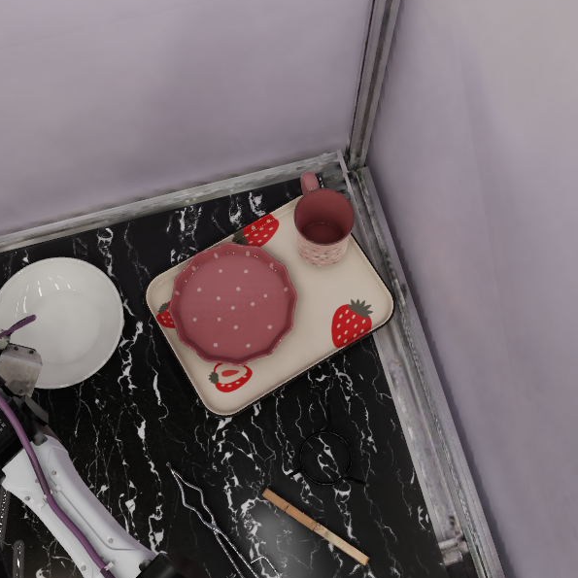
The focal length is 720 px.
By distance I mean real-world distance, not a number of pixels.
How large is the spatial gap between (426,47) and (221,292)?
1.628 feet

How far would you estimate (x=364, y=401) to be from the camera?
1109mm

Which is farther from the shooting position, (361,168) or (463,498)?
(361,168)

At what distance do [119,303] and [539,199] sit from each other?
67.4 cm

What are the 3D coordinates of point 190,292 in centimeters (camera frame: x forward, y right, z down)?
(114.7, -15.7, 0.6)

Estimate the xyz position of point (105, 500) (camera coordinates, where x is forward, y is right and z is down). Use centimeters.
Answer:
(107.0, -27.4, 31.6)

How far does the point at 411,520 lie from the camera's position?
1060 mm

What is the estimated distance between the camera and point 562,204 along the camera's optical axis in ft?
2.059

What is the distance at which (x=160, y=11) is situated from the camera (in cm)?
83.2

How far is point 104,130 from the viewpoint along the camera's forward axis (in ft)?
3.387

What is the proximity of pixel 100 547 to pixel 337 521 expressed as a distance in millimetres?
460

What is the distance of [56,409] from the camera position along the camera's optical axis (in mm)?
1108

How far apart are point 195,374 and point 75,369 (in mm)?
185

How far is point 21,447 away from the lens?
28.90 inches

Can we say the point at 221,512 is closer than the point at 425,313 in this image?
Yes

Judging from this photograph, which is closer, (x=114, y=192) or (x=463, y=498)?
(x=463, y=498)

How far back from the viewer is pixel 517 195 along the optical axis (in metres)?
0.716
